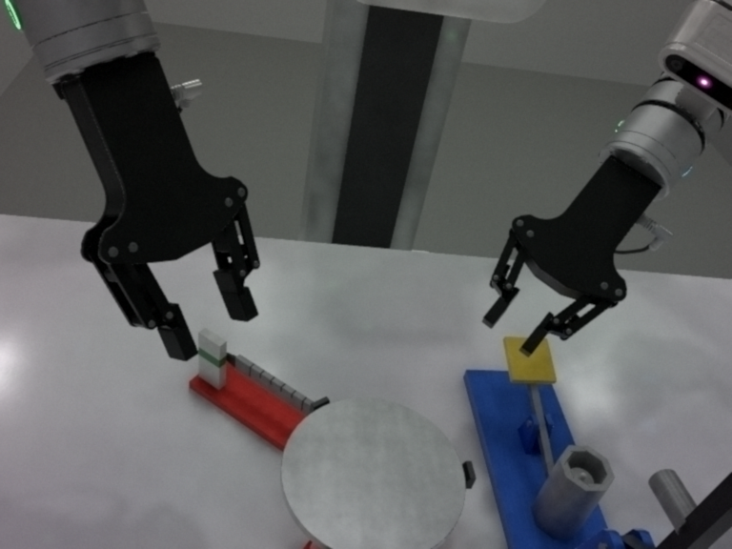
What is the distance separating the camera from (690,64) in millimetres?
398

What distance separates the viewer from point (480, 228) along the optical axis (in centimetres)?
210.6

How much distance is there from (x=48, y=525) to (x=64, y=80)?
0.292m

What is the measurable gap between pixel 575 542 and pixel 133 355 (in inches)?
14.60

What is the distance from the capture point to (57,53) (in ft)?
0.964

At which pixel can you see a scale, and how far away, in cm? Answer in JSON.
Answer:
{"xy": [219, 370], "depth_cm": 51.7}

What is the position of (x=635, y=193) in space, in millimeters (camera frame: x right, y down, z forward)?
(186, -56, 463)

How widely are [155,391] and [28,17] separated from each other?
31.6 cm

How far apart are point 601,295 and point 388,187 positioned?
0.537 m

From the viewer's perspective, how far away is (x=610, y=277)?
1.473 ft

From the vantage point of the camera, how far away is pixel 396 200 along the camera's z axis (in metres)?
0.966

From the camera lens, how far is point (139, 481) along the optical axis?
0.471 m

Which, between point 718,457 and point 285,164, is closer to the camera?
point 718,457

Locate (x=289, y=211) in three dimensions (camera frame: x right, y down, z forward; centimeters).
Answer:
(-23.1, -19.1, 202.0)

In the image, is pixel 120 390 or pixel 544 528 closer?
pixel 544 528

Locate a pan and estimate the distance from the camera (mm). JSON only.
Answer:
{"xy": [368, 494], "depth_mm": 362}

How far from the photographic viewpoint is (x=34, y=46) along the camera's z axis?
0.983 feet

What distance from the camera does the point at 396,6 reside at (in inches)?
24.54

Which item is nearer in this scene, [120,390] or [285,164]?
[120,390]
